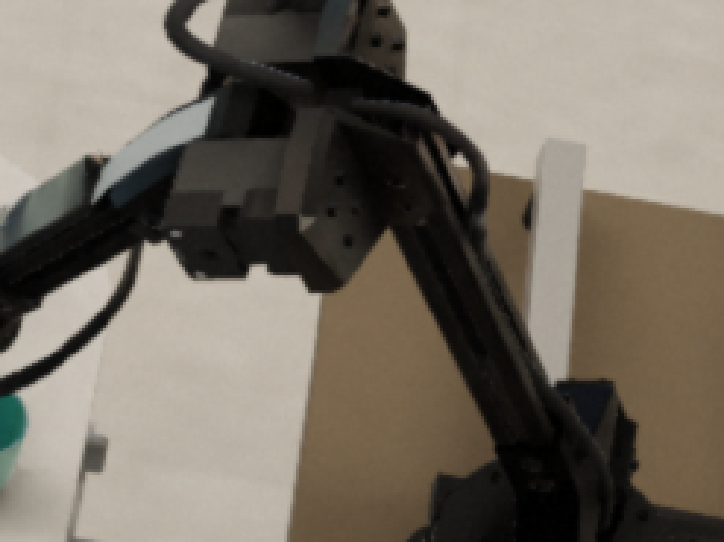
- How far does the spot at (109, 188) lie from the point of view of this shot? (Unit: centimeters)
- 86 cm
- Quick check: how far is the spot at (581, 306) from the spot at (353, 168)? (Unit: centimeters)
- 46 cm
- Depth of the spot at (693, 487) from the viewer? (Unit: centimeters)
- 119 cm
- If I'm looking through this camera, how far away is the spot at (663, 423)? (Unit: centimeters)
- 121 cm
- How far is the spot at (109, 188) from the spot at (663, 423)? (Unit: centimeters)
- 43 cm
